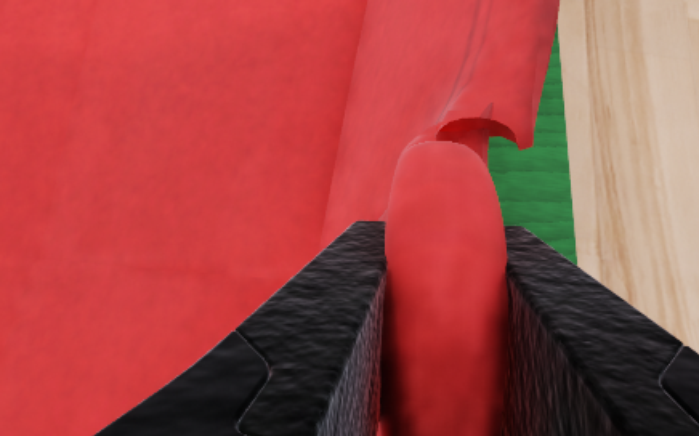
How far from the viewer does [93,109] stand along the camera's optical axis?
20.2cm

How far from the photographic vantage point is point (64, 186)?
7.69 inches

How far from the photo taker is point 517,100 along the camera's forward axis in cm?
12.1

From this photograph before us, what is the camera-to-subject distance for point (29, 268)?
0.188 metres

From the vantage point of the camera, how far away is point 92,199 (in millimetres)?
193

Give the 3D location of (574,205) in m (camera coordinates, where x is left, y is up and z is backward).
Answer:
(-0.087, 0.005, -0.328)

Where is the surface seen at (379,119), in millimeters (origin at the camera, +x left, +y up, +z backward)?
(-6, 20, -171)

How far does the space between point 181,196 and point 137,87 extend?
0.032m

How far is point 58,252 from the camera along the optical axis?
18.9cm

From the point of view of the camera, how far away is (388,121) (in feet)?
0.546

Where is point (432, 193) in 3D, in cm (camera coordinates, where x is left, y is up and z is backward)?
(-0.9, 0.3, -9.1)

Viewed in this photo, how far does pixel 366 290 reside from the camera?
8.2 cm

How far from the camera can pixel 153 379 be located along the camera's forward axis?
0.568 ft
